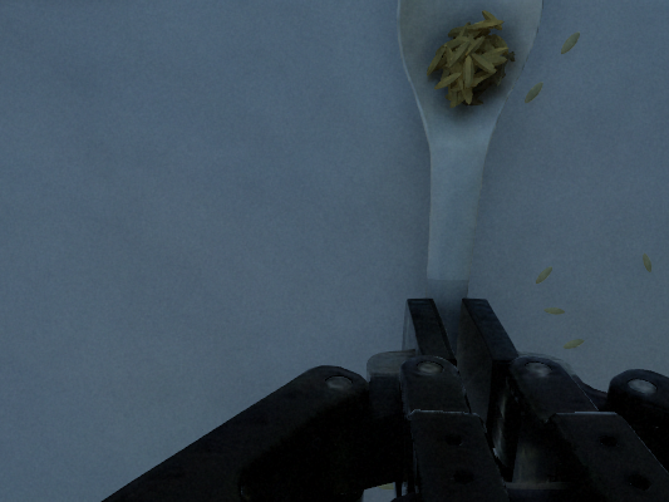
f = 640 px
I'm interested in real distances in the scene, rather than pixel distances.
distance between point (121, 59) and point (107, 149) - 1.2 in
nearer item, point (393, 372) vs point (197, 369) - Point (393, 372)
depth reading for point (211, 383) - 9.1 in
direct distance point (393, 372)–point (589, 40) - 5.4 in
